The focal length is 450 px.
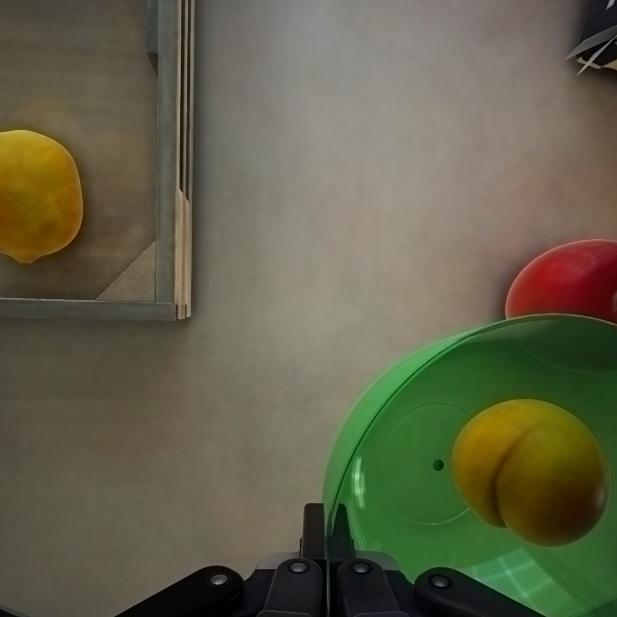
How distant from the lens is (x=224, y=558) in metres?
0.276

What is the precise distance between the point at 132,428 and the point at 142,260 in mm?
111

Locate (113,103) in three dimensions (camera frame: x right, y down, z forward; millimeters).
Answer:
(-110, -115, 260)

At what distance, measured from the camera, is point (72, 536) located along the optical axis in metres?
0.266

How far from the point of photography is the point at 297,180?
0.278 meters

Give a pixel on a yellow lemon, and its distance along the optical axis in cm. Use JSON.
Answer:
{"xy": [30, 190], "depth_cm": 20.8}

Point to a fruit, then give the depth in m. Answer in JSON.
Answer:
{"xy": [537, 487], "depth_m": 0.168}

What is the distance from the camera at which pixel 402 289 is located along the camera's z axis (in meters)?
0.286

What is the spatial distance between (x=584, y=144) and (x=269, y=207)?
0.695 ft

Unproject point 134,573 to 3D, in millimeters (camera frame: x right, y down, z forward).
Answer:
(-105, 160, 270)

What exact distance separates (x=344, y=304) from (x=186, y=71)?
0.155 metres

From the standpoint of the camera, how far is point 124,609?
26.9cm

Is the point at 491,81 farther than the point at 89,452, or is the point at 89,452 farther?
the point at 491,81

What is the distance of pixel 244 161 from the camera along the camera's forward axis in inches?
10.80

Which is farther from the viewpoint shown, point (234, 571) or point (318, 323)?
point (318, 323)

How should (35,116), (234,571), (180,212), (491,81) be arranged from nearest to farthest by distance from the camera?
(234,571), (180,212), (35,116), (491,81)

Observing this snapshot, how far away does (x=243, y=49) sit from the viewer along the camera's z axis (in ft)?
0.897

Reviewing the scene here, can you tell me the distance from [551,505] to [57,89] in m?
0.315

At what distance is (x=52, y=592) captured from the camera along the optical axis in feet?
0.868
